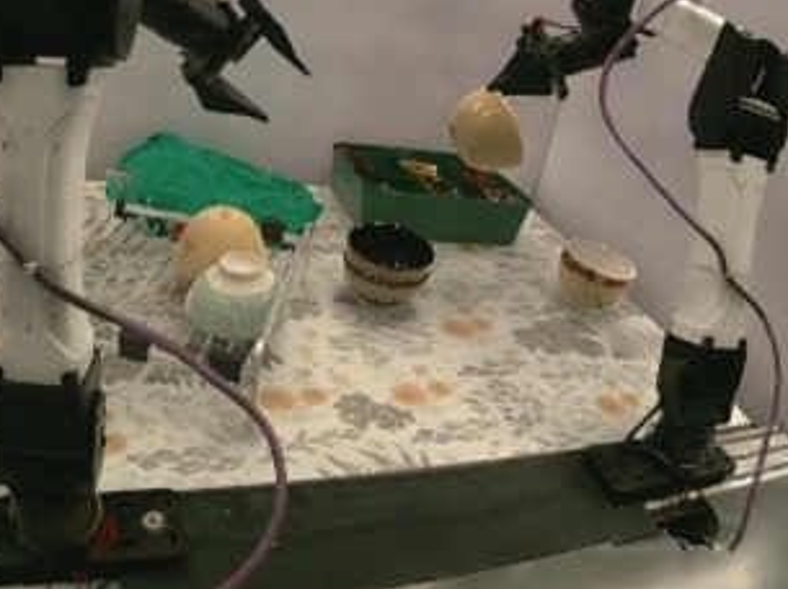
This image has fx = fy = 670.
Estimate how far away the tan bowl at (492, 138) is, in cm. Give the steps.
Actual size ~ 10.3 cm
Edges: (467, 98), (503, 170)
Apparent size = sqrt((503 - 467)**2 + (170 - 98)**2) = 80 px
Depth = focal length * actual size / apparent size = 670 * 10.3 / 80 = 86.3 cm
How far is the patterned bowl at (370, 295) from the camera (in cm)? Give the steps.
Actual size ~ 9.0 cm
Edges: (346, 278), (417, 293)
Apparent size = sqrt((417 - 346)**2 + (293 - 278)**2) = 73 px
Depth = focal length * actual size / apparent size = 670 * 9.0 / 73 = 82.6 cm
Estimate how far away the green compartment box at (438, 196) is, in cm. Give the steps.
Actual size ~ 34.0 cm
Edges: (331, 185), (529, 207)
Apparent size = sqrt((529 - 331)**2 + (207 - 185)**2) = 199 px
Depth = focal length * actual size / apparent size = 670 * 34.0 / 199 = 114.5 cm
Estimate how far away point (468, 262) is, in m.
1.043
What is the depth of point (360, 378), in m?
0.735
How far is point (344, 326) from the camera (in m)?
0.814
